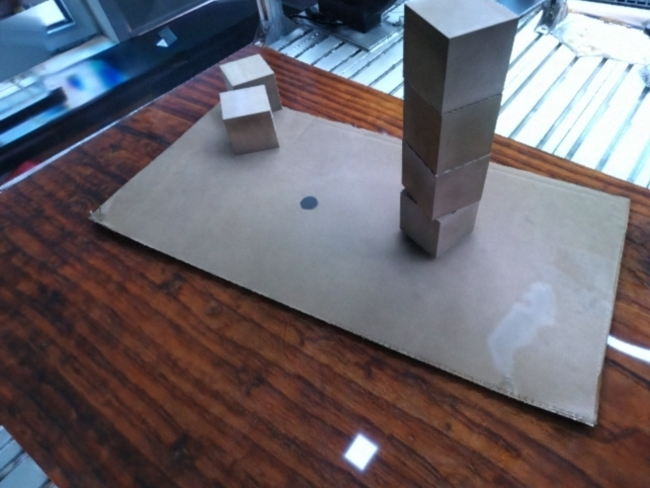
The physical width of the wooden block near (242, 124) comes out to 5.9 centimetres.
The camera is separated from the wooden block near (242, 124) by 55.4 centimetres.
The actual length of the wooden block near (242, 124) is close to 8.2 centimetres.
